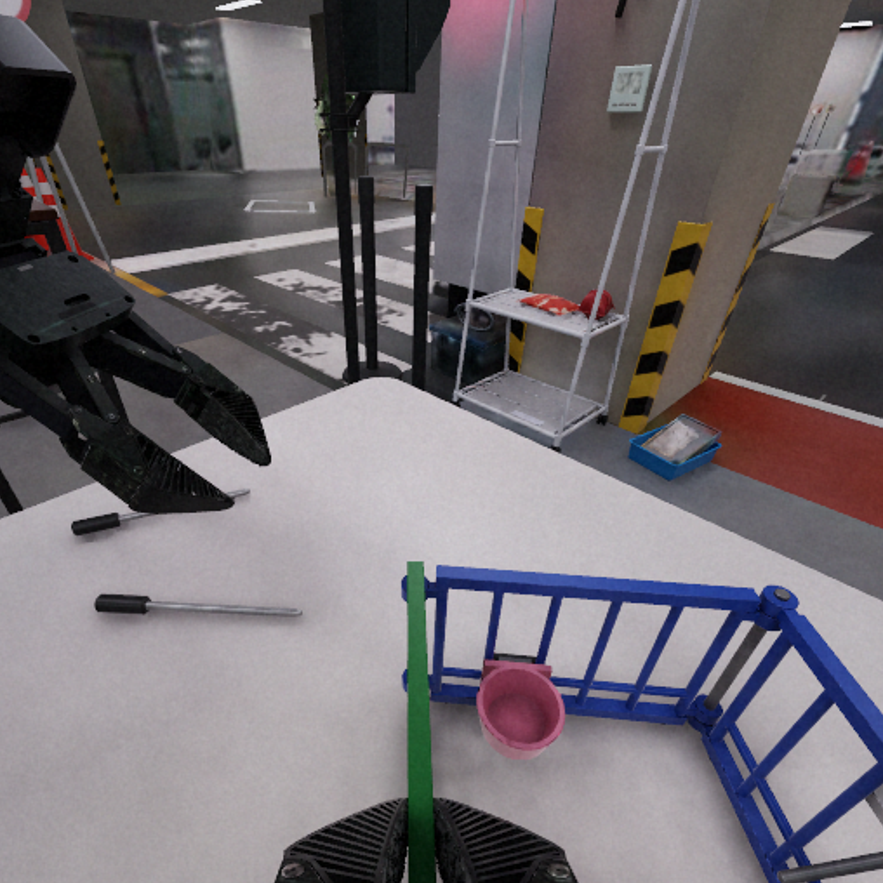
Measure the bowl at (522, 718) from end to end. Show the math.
Physical size ≈ 5.2 cm
Edge pixels: (520, 655), (520, 759)
Size in pixels = 759 − 655 = 104 px
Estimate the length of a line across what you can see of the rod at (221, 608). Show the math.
Physical size ≈ 14.5 cm
Edge pixels: (94, 602), (302, 613)
Size in pixels = √((302 − 94)² + (613 − 602)²) = 208 px
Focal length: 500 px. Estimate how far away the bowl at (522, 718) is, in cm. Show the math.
Depth = focal length × physical size / size in pixels = 500 × 5.2 / 104 = 25.0 cm
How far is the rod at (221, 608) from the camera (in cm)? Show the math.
Depth = focal length × physical size / size in pixels = 500 × 14.5 / 208 = 34.9 cm
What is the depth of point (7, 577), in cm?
38.6
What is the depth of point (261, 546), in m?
0.413
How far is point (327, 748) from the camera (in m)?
0.282
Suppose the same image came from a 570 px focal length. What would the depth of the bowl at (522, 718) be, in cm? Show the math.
Depth = focal length × physical size / size in pixels = 570 × 5.2 / 104 = 28.5 cm
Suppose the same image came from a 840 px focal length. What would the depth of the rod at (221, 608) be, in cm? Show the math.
Depth = focal length × physical size / size in pixels = 840 × 14.5 / 208 = 58.6 cm
